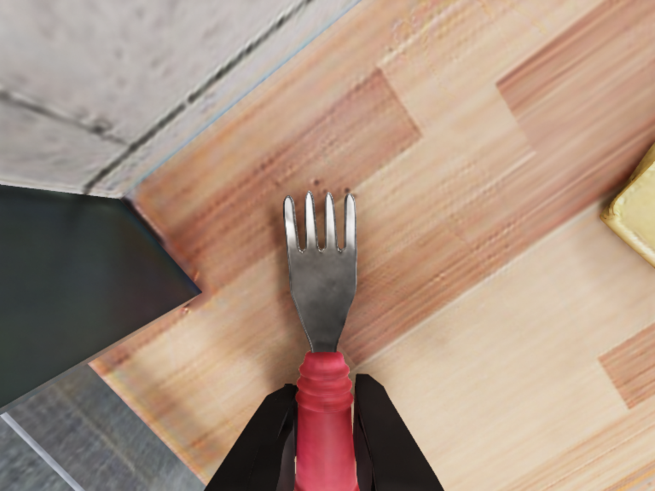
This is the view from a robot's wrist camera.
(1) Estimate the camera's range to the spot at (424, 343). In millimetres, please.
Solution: 87 millimeters.
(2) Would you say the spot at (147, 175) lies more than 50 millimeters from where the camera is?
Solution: Yes.
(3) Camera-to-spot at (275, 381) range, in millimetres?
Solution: 88 millimeters.
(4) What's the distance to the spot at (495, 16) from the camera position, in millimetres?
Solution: 72 millimeters.
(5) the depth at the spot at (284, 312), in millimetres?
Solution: 85 millimeters.
